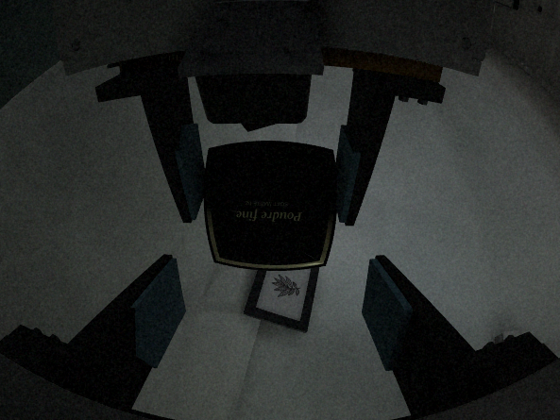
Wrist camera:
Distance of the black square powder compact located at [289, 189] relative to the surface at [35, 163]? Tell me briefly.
0.143 m
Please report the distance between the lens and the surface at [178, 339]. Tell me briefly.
It's roughly 0.251 m from the lens.
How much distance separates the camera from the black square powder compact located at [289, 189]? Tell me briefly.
Somewhere near 0.128 m.
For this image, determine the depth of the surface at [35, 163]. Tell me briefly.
The depth is 0.102 m.
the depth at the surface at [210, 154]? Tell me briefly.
I'd estimate 0.129 m.
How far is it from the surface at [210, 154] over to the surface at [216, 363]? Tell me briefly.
0.338 m
